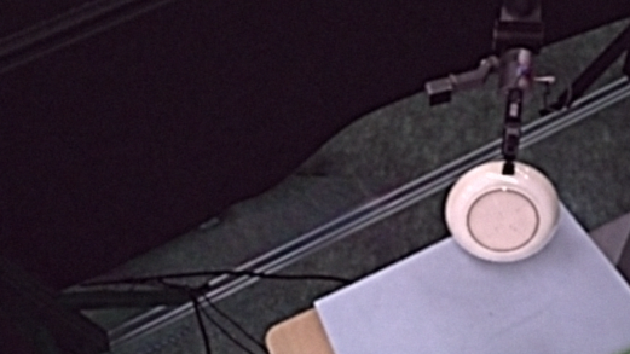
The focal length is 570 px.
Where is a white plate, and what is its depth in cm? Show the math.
Position in the image: (473, 212)
Endpoints: (446, 210), (559, 210)
Size in the image = 559 − 446 = 113 px
True size ≈ 17.5 cm
Depth = focal length × true size / size in the image = 570 × 17.5 / 113 = 88.3 cm
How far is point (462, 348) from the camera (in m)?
0.925
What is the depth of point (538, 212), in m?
0.876
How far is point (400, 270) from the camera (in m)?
1.023
